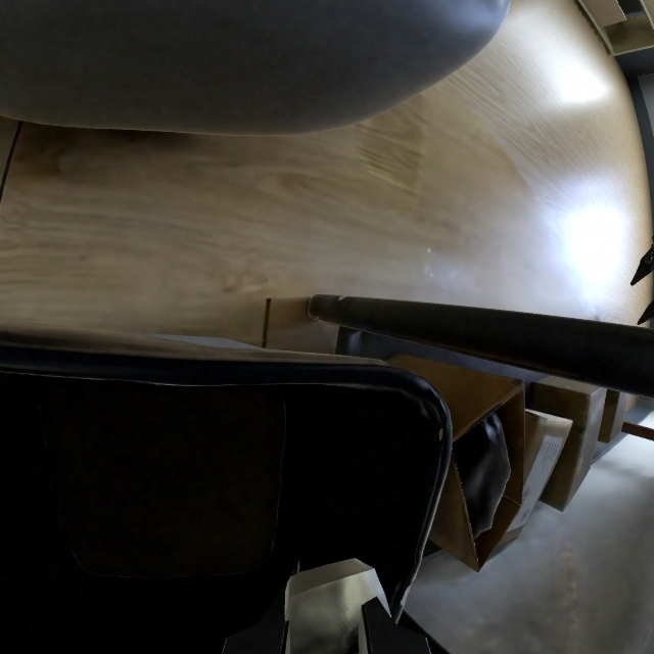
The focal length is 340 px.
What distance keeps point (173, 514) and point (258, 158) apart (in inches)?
13.22

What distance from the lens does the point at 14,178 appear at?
7.97 inches

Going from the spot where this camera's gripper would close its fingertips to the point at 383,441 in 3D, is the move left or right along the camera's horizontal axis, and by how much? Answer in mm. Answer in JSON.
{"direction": "right", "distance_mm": 31}

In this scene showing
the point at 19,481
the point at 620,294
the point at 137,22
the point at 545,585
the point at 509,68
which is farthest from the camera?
the point at 620,294

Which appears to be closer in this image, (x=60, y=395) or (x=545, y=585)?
(x=60, y=395)

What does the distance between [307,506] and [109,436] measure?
0.155m

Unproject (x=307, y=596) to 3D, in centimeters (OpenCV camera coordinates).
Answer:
(-0.4, 5.7, 5.5)

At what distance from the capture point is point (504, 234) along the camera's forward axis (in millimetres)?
529

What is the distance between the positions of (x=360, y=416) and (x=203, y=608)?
20.7 cm

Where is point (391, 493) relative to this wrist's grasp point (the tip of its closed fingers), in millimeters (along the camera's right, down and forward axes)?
(36, 23, 87)

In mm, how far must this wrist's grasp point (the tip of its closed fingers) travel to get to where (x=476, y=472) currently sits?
152

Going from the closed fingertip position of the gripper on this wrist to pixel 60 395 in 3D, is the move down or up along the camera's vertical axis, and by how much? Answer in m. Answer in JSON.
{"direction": "up", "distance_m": 0.025}

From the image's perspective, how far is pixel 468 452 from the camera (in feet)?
0.615

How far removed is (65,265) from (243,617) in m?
0.340

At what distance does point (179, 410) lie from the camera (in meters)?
0.195

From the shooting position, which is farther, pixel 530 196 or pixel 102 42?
pixel 530 196

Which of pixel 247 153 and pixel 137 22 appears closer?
pixel 137 22

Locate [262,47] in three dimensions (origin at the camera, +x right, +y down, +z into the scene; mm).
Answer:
(-33, -142, 128)

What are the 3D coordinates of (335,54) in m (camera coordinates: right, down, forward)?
(0.005, -0.147, 0.141)

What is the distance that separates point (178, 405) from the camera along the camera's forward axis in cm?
19.5

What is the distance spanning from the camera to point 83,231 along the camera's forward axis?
249 millimetres

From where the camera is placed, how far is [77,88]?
4.90 inches

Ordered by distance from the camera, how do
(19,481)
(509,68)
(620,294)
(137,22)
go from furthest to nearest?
1. (620,294)
2. (509,68)
3. (19,481)
4. (137,22)

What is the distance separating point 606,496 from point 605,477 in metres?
0.128

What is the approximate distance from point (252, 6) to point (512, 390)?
25.1 centimetres

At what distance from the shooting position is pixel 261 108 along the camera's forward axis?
19.1 centimetres

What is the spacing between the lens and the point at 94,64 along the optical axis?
110mm
